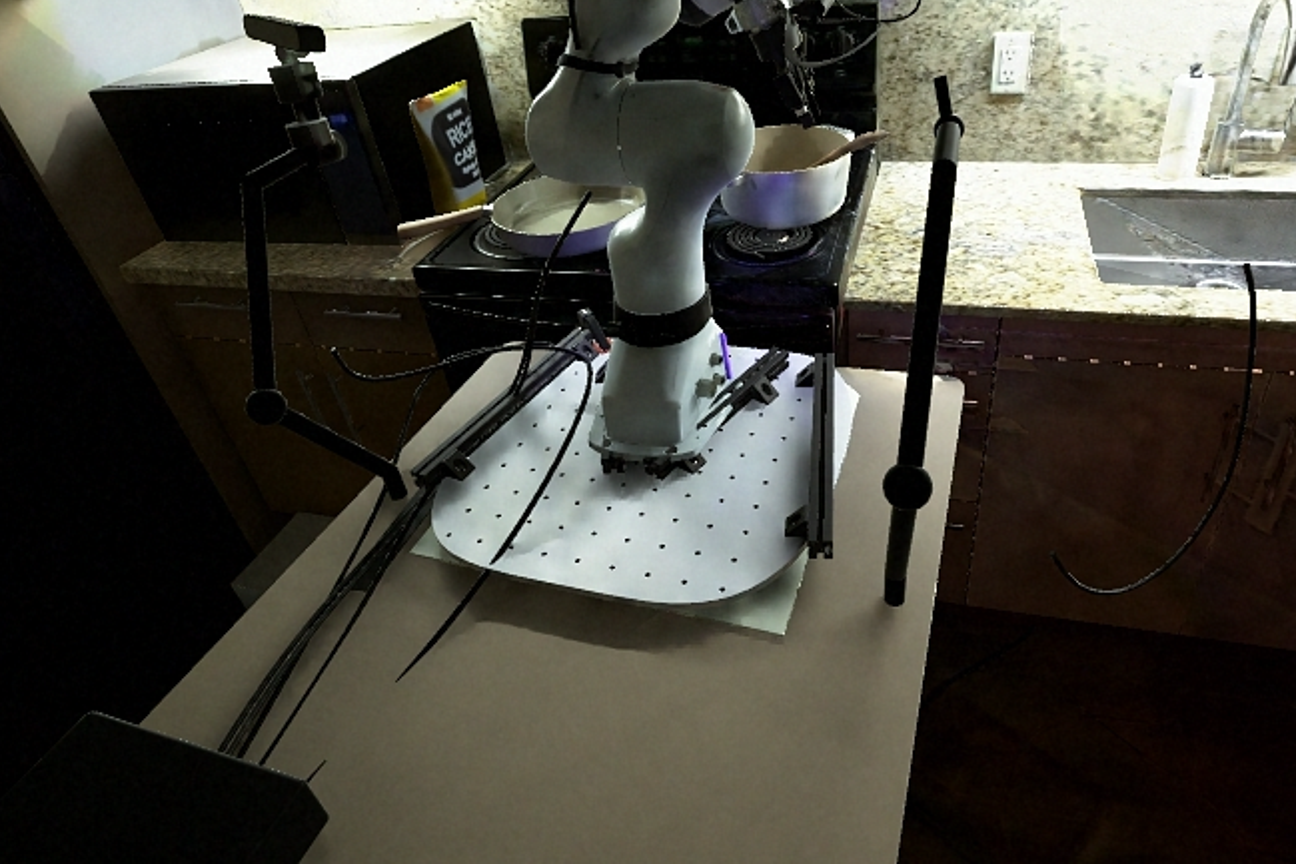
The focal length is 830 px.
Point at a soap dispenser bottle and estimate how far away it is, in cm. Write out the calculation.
Location: (1191, 122)
Edge pixels: (1174, 177), (1199, 59)
Apparent span = √((1199 − 1174)² + (177 − 59)²) = 121 px
True span ≈ 21.3 cm
Depth = focal length × true span ÷ apparent span = 830 × 21.3 ÷ 121 = 146.1 cm
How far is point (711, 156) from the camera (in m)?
0.841
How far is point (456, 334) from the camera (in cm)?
153.9
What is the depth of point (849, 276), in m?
1.424
